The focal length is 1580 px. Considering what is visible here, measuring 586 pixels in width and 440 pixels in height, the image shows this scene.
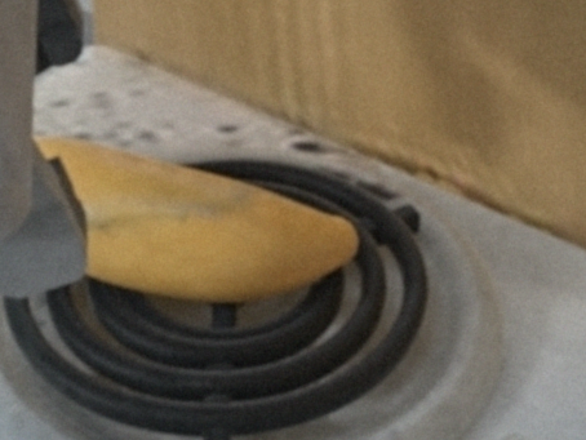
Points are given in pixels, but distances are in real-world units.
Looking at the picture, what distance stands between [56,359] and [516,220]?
132 millimetres

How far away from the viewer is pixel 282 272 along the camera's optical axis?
0.349 meters

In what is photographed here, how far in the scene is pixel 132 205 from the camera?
34.4 centimetres

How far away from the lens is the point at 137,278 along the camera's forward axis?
13.74 inches

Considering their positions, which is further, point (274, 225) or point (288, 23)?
point (288, 23)

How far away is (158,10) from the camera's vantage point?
1.499 feet

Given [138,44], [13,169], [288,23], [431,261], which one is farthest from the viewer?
[138,44]

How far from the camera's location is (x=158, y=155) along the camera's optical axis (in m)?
0.421

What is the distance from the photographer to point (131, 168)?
350 millimetres

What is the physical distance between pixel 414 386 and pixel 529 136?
0.077 m

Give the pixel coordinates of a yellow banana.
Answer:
[207, 245]

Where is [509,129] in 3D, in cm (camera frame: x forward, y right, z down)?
(39.8, 5.5, -2.3)

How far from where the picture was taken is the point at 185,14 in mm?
451

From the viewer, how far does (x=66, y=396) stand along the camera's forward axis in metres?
0.342

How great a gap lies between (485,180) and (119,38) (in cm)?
12.8

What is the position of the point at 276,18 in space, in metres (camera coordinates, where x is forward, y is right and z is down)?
(0.429, -0.004, -0.055)

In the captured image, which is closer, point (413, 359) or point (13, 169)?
point (13, 169)

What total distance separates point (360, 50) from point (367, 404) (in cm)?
10.6
